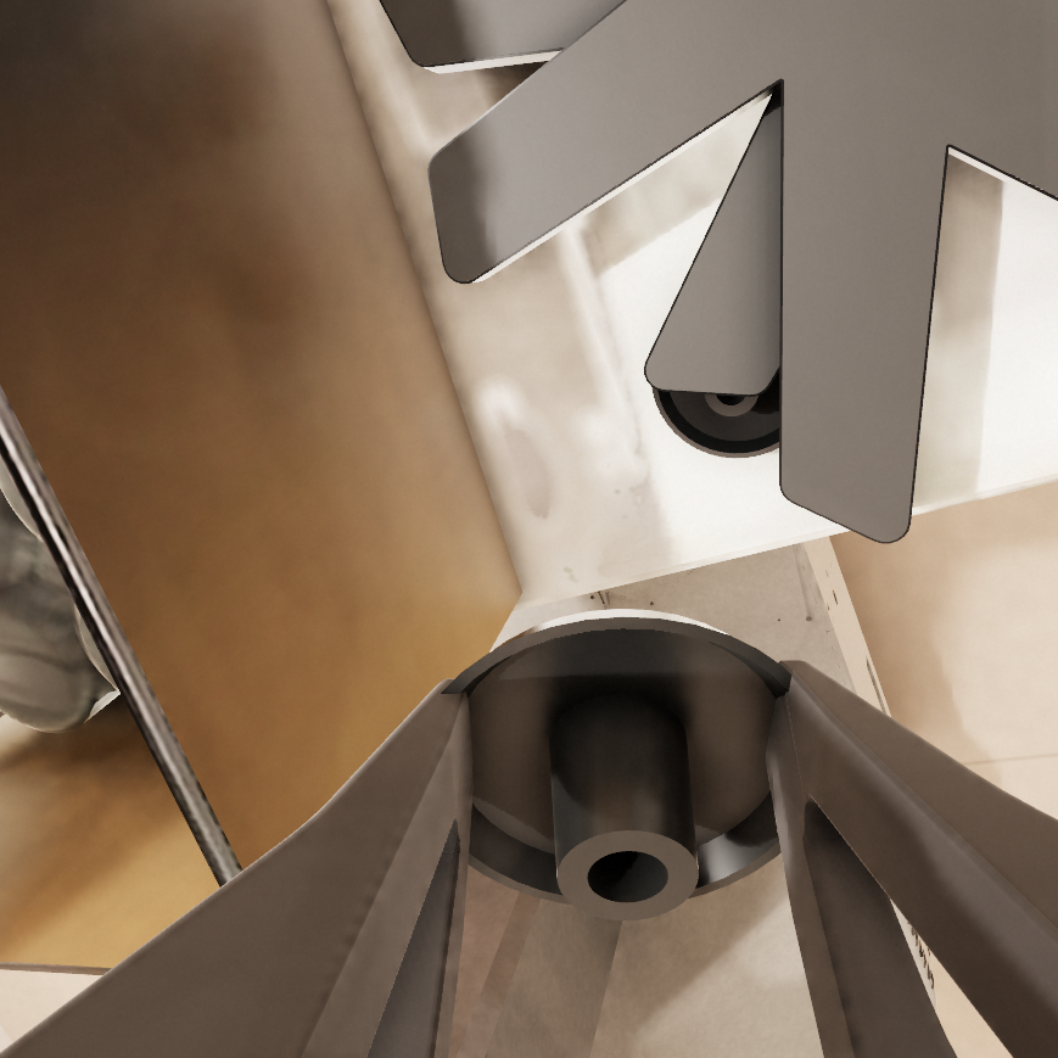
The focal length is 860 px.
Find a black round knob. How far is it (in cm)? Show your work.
Location: (679, 793)
Edges: (602, 917), (620, 609)
Size in the image = √((620 - 602)² + (917 - 609)²) = 309 px
Physical size ≈ 3.2 cm
Depth = focal length × physical size / size in the image = 860 × 3.2 / 309 = 8.9 cm
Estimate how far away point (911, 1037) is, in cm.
7.2
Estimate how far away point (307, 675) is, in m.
0.179
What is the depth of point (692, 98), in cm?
18.8
